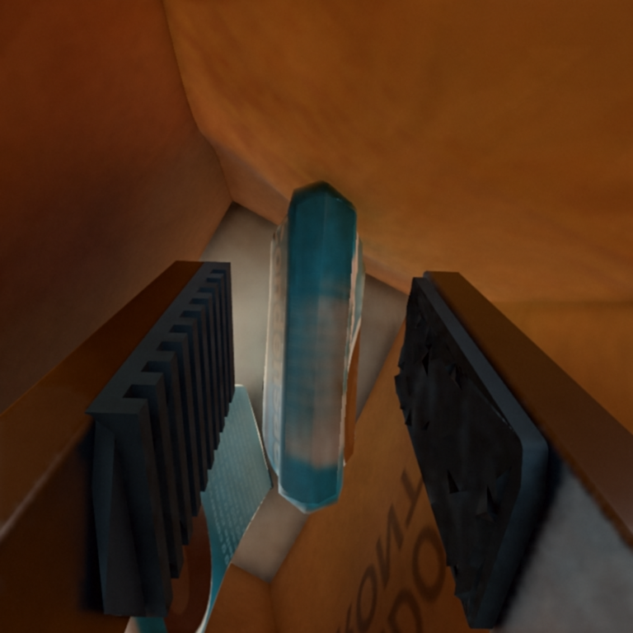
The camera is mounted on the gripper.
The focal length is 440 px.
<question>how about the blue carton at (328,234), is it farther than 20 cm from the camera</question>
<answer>No.</answer>
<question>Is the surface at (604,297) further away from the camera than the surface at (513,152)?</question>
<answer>Yes.</answer>
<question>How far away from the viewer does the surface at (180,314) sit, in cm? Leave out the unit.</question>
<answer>5.0</answer>
